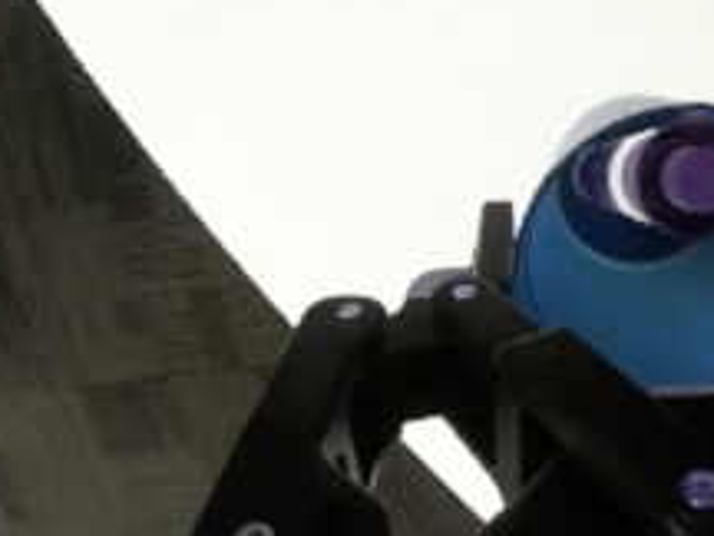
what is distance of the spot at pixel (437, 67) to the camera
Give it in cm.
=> Looks like 31.8 centimetres.
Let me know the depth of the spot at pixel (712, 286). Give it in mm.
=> Around 186 millimetres.
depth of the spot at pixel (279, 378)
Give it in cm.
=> About 10.3 centimetres from the camera.
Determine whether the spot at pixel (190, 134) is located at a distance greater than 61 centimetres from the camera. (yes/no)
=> No
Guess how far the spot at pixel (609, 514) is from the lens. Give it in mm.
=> 75 millimetres or so.
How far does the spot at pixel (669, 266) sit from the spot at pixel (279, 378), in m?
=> roughly 0.152 metres
